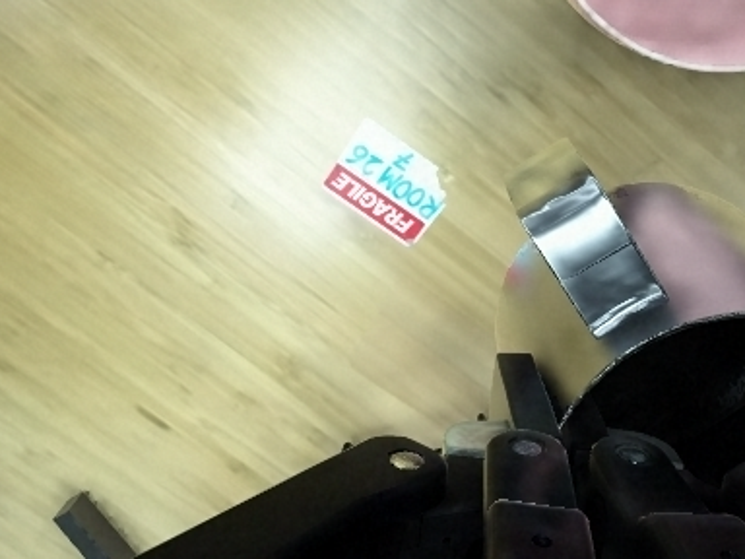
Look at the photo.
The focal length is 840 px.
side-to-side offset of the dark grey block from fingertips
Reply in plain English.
The left/right displacement of the dark grey block relative to the tool tip is 17.7 cm to the left.

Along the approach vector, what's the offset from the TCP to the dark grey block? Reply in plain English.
Moving straight along its axis, the tool tip reaches the level of the dark grey block after 20.1 cm.

